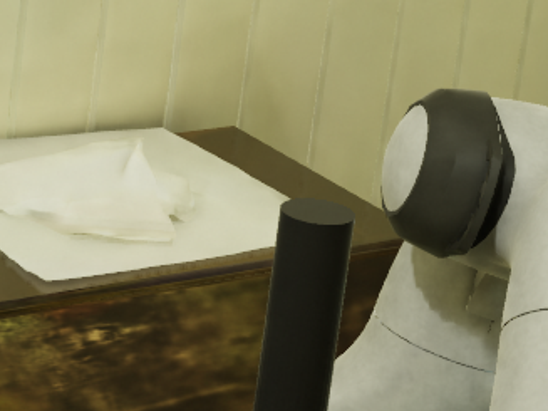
Q1. Work out whether the crumpled white sheet @ (74, 203) or the spot at (441, 69) is the more distant one.
A1. the spot at (441, 69)

Q2. How far does the camera sit from the spot at (253, 282)?
A2. That's 2.53 meters.

Q3. what is distance between the crumpled white sheet @ (74, 203) and the spot at (143, 326)
A3. They're about 0.17 meters apart.

Q4. How do the spot at (143, 326) and the spot at (481, 264) compare, which is closer to the camera?
A4. The spot at (481, 264), it seems.

Q5. At what distance from the camera does the spot at (287, 168) appear?
A5. 2.76 meters, roughly.

Q6. whether the spot at (225, 354) is farther from the viewer than the spot at (471, 331)
True or false?
A6. true

